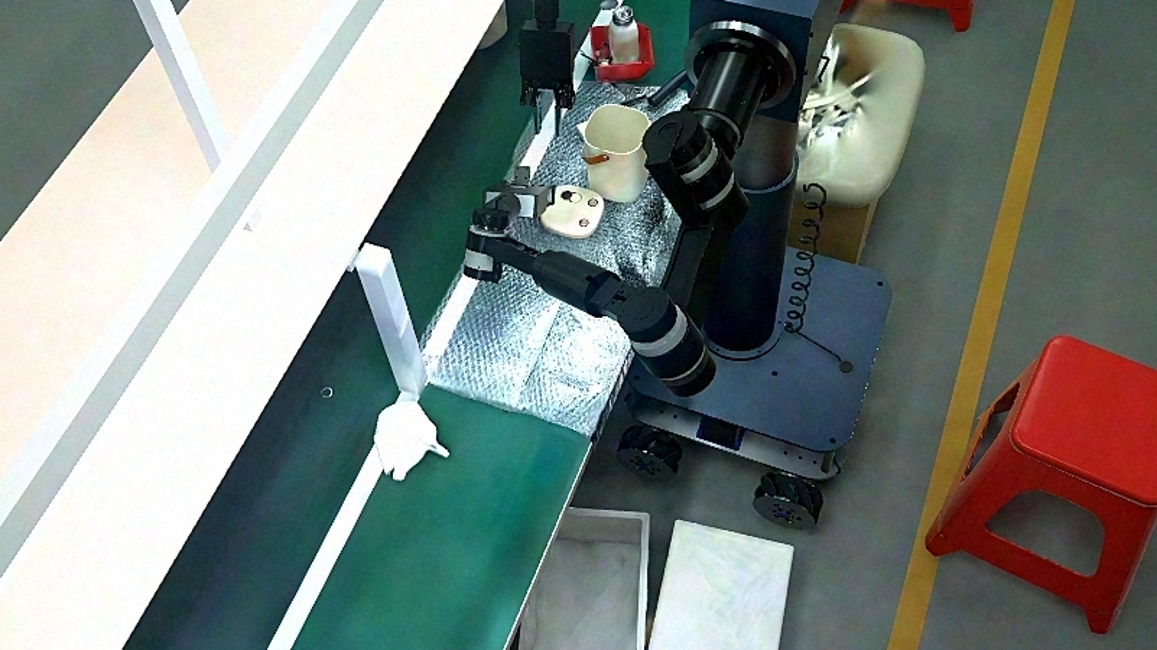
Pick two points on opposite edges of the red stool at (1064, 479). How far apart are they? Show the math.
Actual size ≈ 50.7 cm
Edge pixels: (1021, 578), (1120, 355)
Size in pixels = √((1120 - 1021)² + (578 - 355)²) = 244 px
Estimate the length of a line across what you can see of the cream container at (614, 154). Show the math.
Actual size ≈ 18.5 cm
Edge pixels: (613, 200), (616, 104)
Size in pixels = √((616 - 613)² + (200 - 104)²) = 96 px
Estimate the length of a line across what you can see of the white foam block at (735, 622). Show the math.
Actual size ≈ 24.9 cm
Edge pixels: (657, 605), (781, 632)
Size in pixels = √((781 - 657)² + (632 - 605)²) = 127 px
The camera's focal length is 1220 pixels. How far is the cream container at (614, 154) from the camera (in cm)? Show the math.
Distance = focal length × actual size / size in pixels = 1220 × 18.5 / 96 = 235.1 cm
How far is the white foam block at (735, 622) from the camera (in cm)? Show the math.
Distance = focal length × actual size / size in pixels = 1220 × 24.9 / 127 = 239.2 cm
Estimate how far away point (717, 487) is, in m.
2.78
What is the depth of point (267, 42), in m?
2.14
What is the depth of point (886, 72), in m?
2.86
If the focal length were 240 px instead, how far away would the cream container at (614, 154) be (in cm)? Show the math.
Distance = focal length × actual size / size in pixels = 240 × 18.5 / 96 = 46.2 cm
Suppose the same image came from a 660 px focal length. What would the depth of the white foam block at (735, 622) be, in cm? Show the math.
Distance = focal length × actual size / size in pixels = 660 × 24.9 / 127 = 129.4 cm
